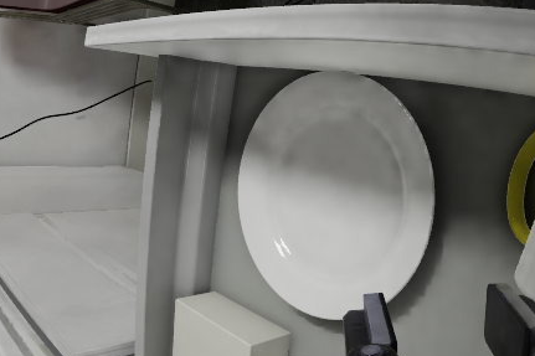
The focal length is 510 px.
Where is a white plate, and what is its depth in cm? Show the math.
Position in the image: (309, 191)
Endpoints: (336, 71), (336, 319)
Apparent size = 319 - 71 = 248 px
Physical size ≈ 18.5 cm
Depth = focal length * physical size / apparent size = 510 * 18.5 / 248 = 38.0 cm
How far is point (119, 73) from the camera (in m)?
1.642
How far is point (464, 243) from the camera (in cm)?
33.1
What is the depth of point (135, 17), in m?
1.622
